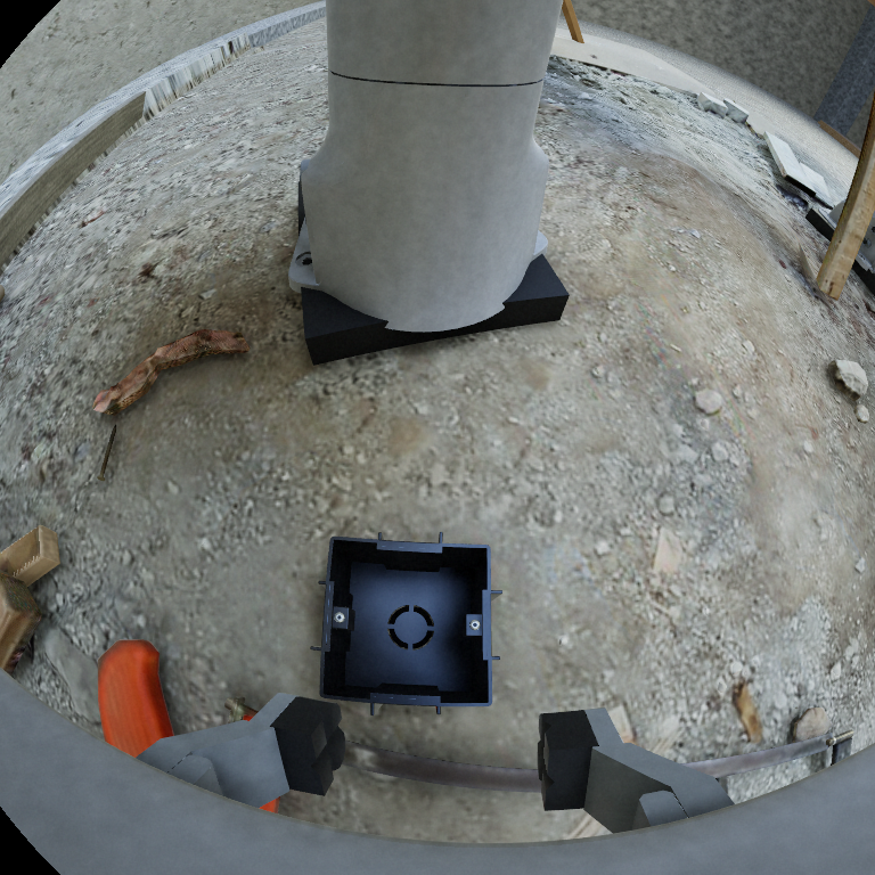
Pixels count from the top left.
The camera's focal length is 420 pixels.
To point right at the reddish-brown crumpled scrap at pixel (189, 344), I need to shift 189 mm to the left and 142 mm up.
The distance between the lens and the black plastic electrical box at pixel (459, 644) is 183 mm.
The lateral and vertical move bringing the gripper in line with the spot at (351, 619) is 43 mm to the left and 3 mm up.
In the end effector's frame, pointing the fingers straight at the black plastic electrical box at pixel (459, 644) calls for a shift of 3 mm to the left and 21 mm down.
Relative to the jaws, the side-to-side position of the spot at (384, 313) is 50 mm to the left.
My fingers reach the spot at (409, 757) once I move 23 mm to the left, 66 mm down and 71 mm forward.
